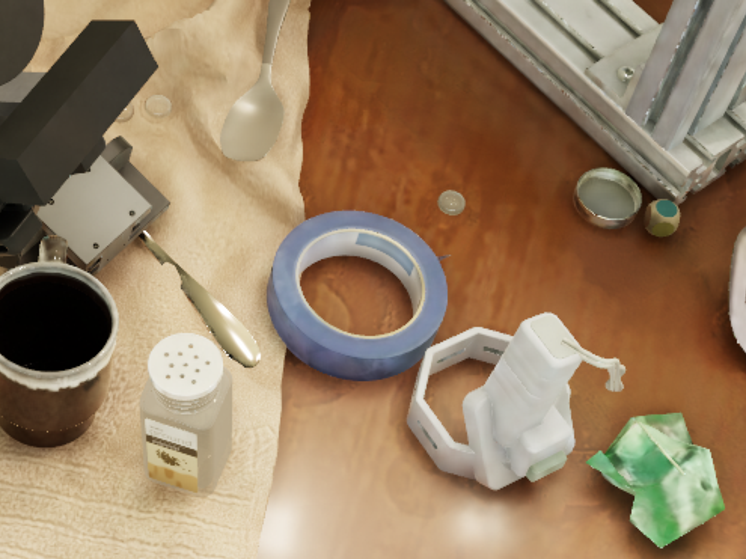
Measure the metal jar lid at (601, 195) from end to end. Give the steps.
Real span ≈ 4.4 cm
Edges: (577, 183), (637, 213)
Span in pixels = √((637 − 577)² + (213 − 183)²) = 67 px
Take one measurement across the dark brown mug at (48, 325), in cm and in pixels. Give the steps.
Real span ≈ 11.8 cm
Edges: (48, 236), (48, 447)
Span in pixels = 447 − 236 = 211 px
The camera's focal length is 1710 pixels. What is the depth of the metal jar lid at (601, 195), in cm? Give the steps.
Distance from the camera = focal length × real span ÷ span in pixels = 1710 × 4.4 ÷ 67 = 112.3 cm
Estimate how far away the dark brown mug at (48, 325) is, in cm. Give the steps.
Distance from the camera = focal length × real span ÷ span in pixels = 1710 × 11.8 ÷ 211 = 95.6 cm
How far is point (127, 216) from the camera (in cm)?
99.8
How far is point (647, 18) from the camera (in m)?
1.16
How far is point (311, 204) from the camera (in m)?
1.09
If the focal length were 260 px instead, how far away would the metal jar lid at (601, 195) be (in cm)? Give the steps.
Distance from the camera = focal length × real span ÷ span in pixels = 260 × 4.4 ÷ 67 = 17.1 cm
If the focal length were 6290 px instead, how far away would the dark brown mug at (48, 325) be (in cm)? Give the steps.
Distance from the camera = focal length × real span ÷ span in pixels = 6290 × 11.8 ÷ 211 = 351.8 cm
